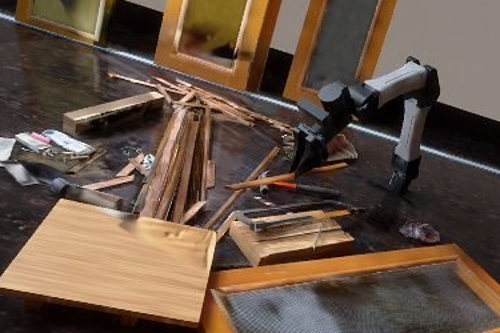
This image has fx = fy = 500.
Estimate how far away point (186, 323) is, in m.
0.862
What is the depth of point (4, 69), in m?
1.600
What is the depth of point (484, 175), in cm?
205.5
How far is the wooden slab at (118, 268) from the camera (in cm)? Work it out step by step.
True size: about 33.0 cm
Opposite edges: (22, 248), (206, 287)
Apparent size = sqrt((206 - 22)^2 + (287 - 248)^2) = 188 px
Depth = focal length * true size / apparent size = 500 * 33.0 / 188 = 87.8 cm
